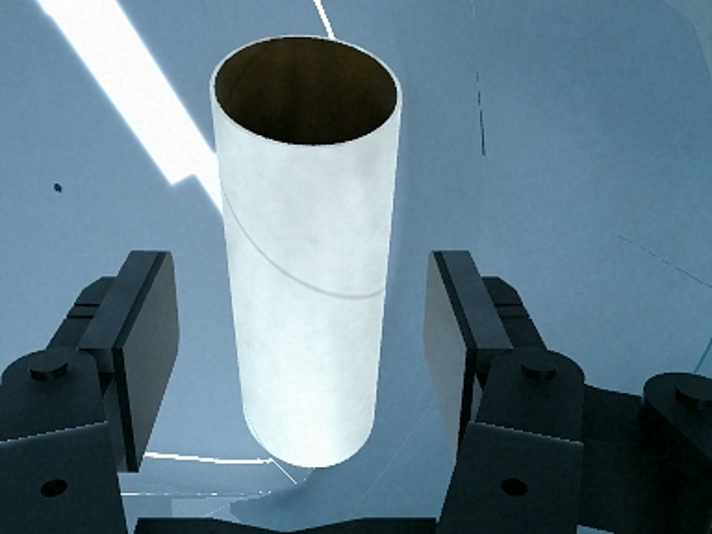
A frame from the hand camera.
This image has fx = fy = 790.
Give me the range from the camera to the spot at (381, 243).
Depth: 17.5cm.
Could you estimate how far the white cardboard tube near (308, 99) is from the camera?
The white cardboard tube near (308, 99) sits about 18.9cm away.
From where this photo was taken, how far away is the spot at (319, 319)?
It's 17.9cm away.
Seen from the camera, which is farther off, the spot at (230, 128) or the spot at (369, 386)?
The spot at (369, 386) is deeper.
Camera-to-spot at (342, 121) range?
19.0cm or so.
Give an estimate of the distance between the white cardboard tube near (308, 99) and the spot at (488, 492).
It comes to 13.1cm.
If I drew a straight line from the spot at (381, 243) to the spot at (342, 121), how long would it be?
Roughly 3.4cm.
